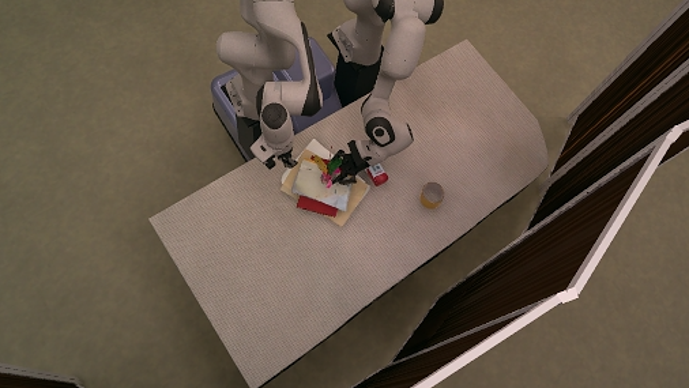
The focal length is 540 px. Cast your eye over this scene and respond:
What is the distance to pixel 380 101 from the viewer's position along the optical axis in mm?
1815

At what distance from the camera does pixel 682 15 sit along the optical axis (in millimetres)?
2239

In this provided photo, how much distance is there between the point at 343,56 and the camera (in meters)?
2.185

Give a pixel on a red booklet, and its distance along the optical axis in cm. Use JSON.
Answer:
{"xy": [302, 200], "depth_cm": 191.7}

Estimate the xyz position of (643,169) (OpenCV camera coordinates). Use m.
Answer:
(0.579, -0.047, 1.040)

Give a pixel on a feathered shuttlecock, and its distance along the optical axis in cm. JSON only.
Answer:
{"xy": [334, 166], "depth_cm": 184.5}

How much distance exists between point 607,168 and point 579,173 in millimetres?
346

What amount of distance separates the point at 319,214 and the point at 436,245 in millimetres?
437

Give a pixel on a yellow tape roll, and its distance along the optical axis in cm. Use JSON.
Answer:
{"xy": [422, 198], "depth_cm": 196.0}

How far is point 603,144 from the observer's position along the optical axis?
2.331m

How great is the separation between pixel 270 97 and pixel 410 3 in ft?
1.652

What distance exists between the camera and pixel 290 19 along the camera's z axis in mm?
1441

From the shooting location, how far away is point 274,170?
1.971 metres

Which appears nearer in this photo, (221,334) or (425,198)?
(221,334)

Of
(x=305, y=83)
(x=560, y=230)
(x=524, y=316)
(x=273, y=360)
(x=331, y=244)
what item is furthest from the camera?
(x=331, y=244)

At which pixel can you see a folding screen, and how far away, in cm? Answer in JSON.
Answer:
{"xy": [631, 100], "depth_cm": 225.8}

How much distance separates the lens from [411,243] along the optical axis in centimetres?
193.1

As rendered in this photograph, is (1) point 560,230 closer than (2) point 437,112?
Yes

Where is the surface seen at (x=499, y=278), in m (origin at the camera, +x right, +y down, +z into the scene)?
(0.455, 0.249, 1.580)

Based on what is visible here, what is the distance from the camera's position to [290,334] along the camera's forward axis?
1.759 meters

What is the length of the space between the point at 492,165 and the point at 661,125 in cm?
57.9
